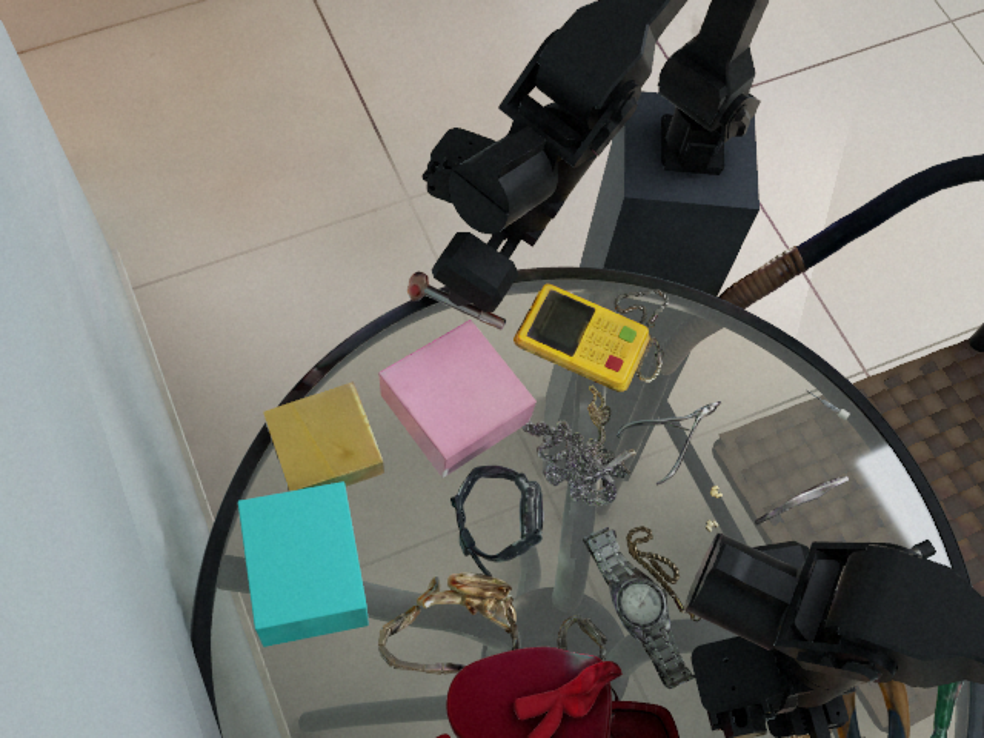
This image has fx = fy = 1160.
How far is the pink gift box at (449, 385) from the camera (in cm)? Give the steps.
True size ≈ 10.8 cm
Edges: (423, 346), (491, 447)
Size in the image = sqrt((491 - 423)^2 + (447 - 346)^2) = 122 px
Distance = focal length * true size / size in the image = 1160 * 10.8 / 122 = 102.7 cm
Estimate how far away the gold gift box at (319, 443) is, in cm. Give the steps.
True size ≈ 8.2 cm
Edges: (278, 458), (370, 427)
Size in the image = sqrt((370 - 278)^2 + (458 - 427)^2) = 97 px
Distance = focal length * true size / size in the image = 1160 * 8.2 / 97 = 98.1 cm
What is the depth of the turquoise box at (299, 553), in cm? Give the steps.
True size ≈ 11.9 cm
Edges: (288, 492), (314, 636)
Size in the image = sqrt((314 - 288)^2 + (636 - 492)^2) = 146 px
Distance = focal length * true size / size in the image = 1160 * 11.9 / 146 = 94.5 cm
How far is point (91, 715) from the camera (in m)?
0.489
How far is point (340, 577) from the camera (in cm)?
92.4
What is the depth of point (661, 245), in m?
1.259
